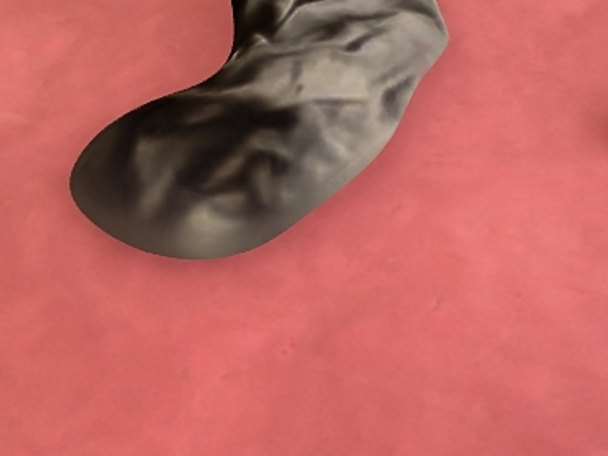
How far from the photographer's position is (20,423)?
1.931 ft

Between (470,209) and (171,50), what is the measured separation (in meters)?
0.22

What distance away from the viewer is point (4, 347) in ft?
2.02

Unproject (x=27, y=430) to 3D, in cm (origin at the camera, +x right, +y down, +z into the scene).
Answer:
(-13.3, 9.7, 58.6)

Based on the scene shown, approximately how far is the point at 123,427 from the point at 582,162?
27.0cm

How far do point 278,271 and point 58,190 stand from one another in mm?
141

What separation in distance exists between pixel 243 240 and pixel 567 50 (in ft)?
0.72

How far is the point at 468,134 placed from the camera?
0.66 m

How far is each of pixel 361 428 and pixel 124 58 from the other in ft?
0.95

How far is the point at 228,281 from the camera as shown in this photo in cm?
62.1

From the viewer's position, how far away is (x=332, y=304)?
604 millimetres

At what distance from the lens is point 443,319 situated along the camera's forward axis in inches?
23.25

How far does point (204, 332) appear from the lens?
60.5 centimetres

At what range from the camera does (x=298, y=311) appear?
0.60 metres

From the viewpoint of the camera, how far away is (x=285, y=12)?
669 millimetres

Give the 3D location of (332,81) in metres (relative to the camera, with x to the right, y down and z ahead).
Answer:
(0.015, -0.077, 0.633)

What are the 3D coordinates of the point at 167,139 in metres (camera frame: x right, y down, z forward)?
(-0.072, -0.047, 0.640)
